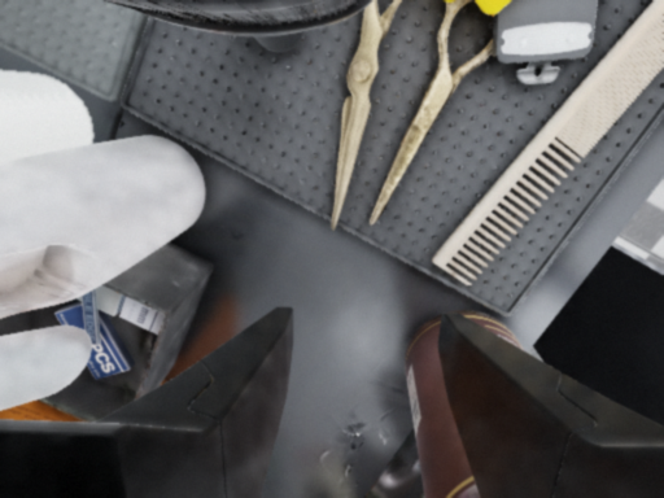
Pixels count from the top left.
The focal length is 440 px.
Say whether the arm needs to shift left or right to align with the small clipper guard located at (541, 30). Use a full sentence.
To line up with the small clipper guard located at (541, 30), the gripper must shift right.

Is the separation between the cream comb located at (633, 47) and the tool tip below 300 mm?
Yes

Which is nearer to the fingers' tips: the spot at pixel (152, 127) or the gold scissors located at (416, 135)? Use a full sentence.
Of the two candidates, the spot at pixel (152, 127) and the gold scissors located at (416, 135), the one nearest the TCP is the gold scissors located at (416, 135).

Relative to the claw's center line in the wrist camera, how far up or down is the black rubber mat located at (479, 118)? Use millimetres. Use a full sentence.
In the gripper frame, the vertical correction needed to align with the black rubber mat located at (479, 118) is 42 mm up.

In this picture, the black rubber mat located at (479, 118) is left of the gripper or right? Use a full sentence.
The side of the gripper that the black rubber mat located at (479, 118) is on is the right.

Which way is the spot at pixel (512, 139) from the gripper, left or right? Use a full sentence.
The spot at pixel (512, 139) lies to the gripper's right.

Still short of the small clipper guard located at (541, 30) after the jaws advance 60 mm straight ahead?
Yes

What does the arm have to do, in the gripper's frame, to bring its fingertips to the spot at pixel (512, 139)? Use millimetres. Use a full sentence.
The TCP reaches the spot at pixel (512, 139) after a tool-frame translation of 84 mm right, 31 mm up and 139 mm forward.

